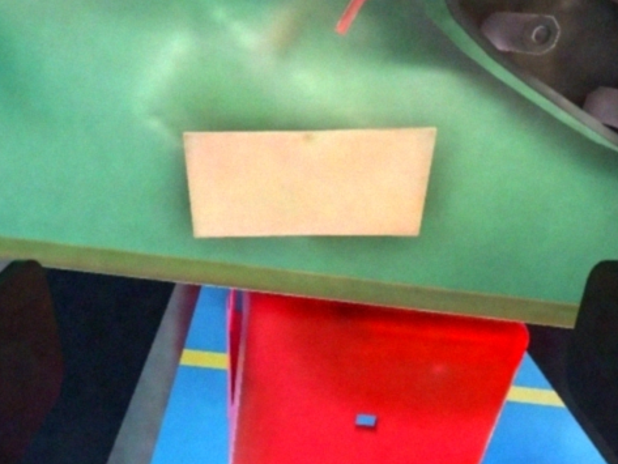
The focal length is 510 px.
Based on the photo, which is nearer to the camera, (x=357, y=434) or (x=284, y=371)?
(x=284, y=371)

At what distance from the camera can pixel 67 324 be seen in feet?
1.312

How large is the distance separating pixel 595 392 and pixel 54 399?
7.4cm

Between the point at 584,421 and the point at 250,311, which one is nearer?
the point at 250,311

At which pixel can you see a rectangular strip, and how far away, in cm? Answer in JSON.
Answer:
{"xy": [268, 170], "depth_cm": 10.8}

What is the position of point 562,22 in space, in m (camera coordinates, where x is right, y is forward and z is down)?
(0.050, 0.105, -0.041)

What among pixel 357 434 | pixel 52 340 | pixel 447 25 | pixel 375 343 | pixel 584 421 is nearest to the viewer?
pixel 52 340

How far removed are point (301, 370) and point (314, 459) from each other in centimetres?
12.0

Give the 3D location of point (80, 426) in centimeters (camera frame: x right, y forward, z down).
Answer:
(-14.3, 31.0, 12.1)

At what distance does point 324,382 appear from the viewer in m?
0.502

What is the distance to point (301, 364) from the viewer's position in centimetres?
49.1

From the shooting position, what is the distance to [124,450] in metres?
0.335

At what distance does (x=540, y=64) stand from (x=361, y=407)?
18.19 inches

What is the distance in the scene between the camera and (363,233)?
0.385 feet

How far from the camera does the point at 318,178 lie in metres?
0.109

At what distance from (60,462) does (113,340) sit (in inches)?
4.63

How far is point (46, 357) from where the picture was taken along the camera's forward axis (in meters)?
0.067

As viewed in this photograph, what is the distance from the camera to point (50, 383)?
6.8 centimetres
